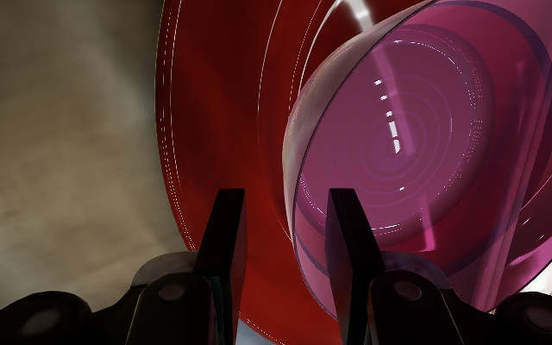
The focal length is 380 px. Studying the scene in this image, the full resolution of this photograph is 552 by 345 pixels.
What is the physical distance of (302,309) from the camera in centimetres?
16.0

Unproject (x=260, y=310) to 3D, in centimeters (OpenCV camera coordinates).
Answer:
(-0.6, 5.4, 14.9)

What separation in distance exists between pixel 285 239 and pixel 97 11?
101mm

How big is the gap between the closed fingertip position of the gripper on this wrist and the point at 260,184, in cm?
3.1

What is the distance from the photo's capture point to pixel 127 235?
0.480ft

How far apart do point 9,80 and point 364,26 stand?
119 mm

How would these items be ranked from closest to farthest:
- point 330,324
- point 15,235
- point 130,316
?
point 130,316
point 15,235
point 330,324

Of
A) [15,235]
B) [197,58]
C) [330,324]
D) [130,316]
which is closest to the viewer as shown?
[130,316]

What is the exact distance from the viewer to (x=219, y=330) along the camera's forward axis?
75 millimetres

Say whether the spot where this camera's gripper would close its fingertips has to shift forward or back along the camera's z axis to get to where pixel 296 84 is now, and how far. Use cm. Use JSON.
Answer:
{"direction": "forward", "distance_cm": 3.3}

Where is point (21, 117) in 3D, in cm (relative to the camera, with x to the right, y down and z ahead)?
(-8.0, -1.7, 12.0)

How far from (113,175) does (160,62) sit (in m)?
0.053

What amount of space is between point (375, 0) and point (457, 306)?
0.111 m

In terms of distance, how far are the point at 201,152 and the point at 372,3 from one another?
0.082 metres

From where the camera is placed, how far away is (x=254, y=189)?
0.444 ft

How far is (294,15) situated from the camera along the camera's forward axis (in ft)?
0.407

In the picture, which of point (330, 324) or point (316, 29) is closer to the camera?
point (316, 29)

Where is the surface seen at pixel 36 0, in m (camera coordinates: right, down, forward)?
(-0.069, -0.050, 0.110)

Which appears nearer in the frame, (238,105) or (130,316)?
(130,316)

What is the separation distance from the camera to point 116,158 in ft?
0.439

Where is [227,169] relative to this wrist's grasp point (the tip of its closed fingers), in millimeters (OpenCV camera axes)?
(-19, -14, 19)

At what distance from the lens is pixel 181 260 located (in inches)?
3.03

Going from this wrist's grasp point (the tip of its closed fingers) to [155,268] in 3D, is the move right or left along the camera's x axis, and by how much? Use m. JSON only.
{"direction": "left", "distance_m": 0.026}

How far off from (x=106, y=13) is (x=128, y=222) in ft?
0.240

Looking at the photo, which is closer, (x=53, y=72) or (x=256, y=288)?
(x=53, y=72)

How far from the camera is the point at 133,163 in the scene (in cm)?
13.6

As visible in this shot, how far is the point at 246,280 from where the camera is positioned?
0.143m
